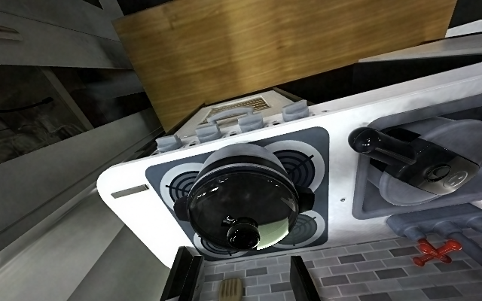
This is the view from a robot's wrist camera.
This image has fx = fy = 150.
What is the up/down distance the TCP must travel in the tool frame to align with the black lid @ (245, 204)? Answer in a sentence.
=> The TCP, moving up or down in the tool frame to center on the black lid @ (245, 204), needs to go 30mm up.
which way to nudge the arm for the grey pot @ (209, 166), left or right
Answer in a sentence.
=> To line up with the grey pot @ (209, 166), the gripper must shift left.
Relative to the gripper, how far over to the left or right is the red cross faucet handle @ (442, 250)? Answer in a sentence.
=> The side-to-side move that centers the gripper on the red cross faucet handle @ (442, 250) is 275mm right.
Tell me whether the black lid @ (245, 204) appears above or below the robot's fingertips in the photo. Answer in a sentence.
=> The black lid @ (245, 204) appears above the robot's fingertips in the photo.
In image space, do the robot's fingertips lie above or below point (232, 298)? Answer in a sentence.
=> The robot's fingertips appear above point (232, 298) in the image.
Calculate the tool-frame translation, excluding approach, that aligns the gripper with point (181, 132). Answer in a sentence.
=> To line the gripper up with point (181, 132) in its own frame, it should move 141mm left and 90mm up.
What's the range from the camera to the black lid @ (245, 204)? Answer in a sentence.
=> The distance between the lens and the black lid @ (245, 204) is 136mm.
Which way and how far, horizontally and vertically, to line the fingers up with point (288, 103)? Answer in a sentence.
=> The planar move that aligns the end effector with point (288, 103) is 107mm right and 158mm up.
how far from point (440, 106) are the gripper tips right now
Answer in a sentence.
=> Point (440, 106) is located 265mm from the end effector's fingertips.
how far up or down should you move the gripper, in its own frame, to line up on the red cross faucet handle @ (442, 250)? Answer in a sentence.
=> In the gripper's own frame, the vertical correction needed to align with the red cross faucet handle @ (442, 250) is 69mm down.
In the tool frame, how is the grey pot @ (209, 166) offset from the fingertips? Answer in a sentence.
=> In the tool frame, the offset from the fingertips to the grey pot @ (209, 166) is 36mm left, 60mm up and 48mm forward.
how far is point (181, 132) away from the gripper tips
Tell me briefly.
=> Distance from the fingertips to point (181, 132): 298mm.
